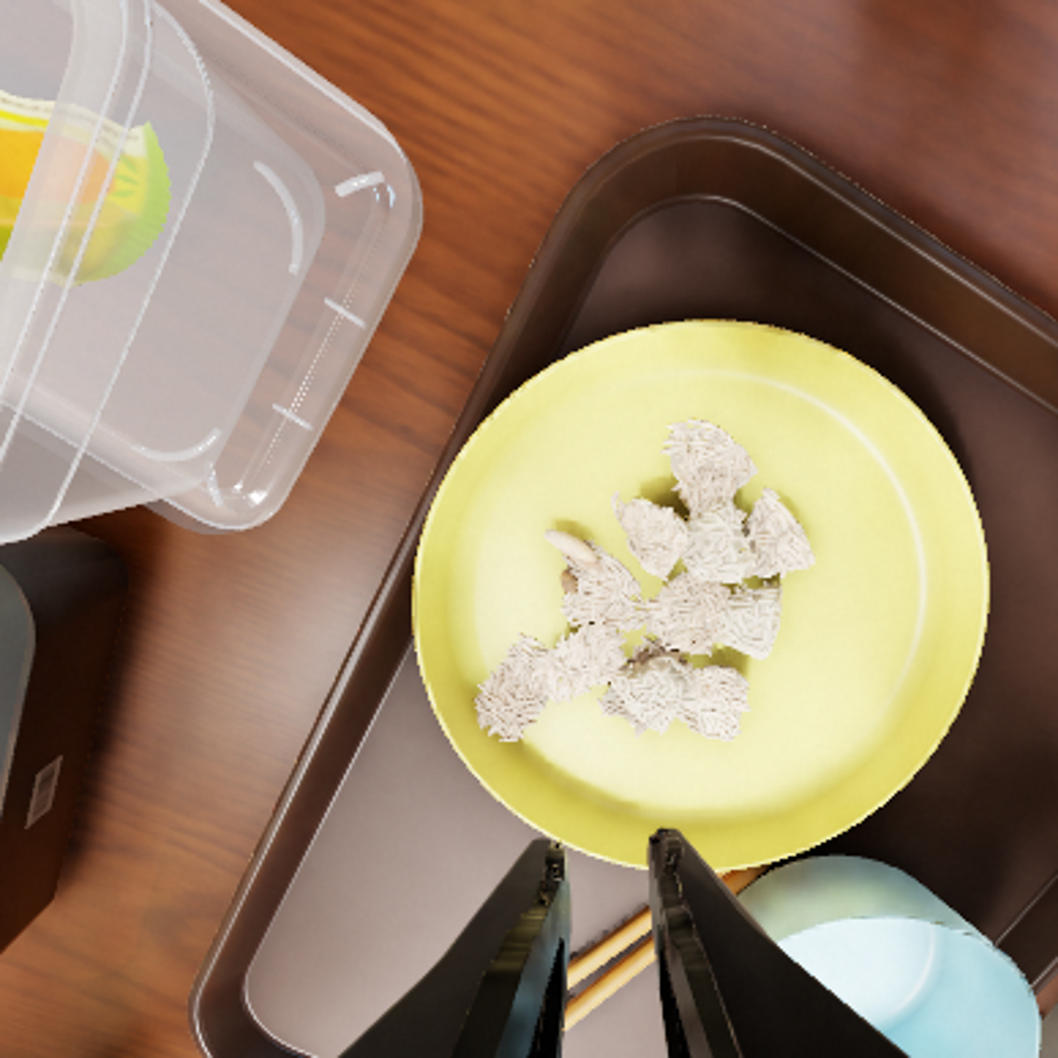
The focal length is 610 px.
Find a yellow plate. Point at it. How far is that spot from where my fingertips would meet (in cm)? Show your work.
Where the fingertips would meet: at (615, 866), depth ≈ 9.2 cm
Yellow plate: at (822, 726), depth ≈ 22.6 cm
Ahead = object depth - fingertip depth = 22.6 - 9.2 = 13.4 cm
Right of the fingertips ≈ 7.6 cm
Down from the fingertips ≈ 0.7 cm
Distance = √(ahead² + right² + down²) = √(13.4² + 7.6² + 0.7²) = 15.4 cm
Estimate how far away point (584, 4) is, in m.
0.174
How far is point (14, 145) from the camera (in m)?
0.170
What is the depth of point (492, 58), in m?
0.178
